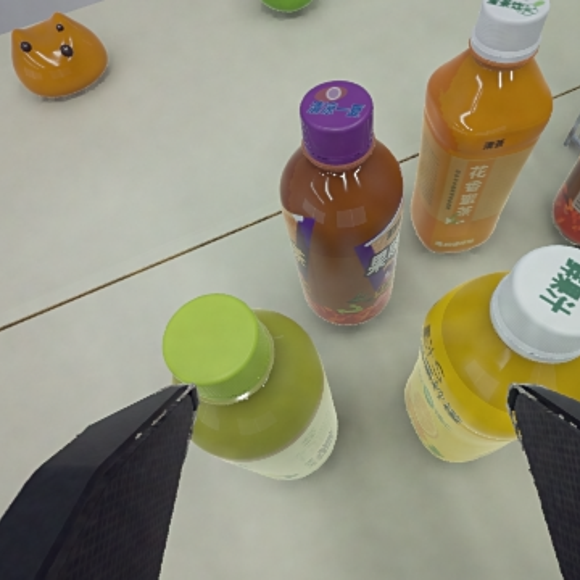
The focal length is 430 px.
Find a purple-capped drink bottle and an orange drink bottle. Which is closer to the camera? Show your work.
Purple-capped drink bottle: at (347, 207), depth ≈ 18.4 cm
Orange drink bottle: at (498, 134), depth ≈ 20.9 cm
Comparison: 18.4 < 20.9
Answer: purple-capped drink bottle
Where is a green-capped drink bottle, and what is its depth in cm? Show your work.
Position in the image: (289, 424)
Endpoints: (241, 466), (314, 341)
Size in pixels = √((314 − 241)² + (466 − 341)²) = 145 px
Real size ≈ 5.3 cm
Depth = focal length × real size / size in pixels = 430 × 5.3 / 145 = 15.7 cm
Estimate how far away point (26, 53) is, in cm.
40.5
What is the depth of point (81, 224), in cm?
36.1
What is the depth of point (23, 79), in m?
0.421
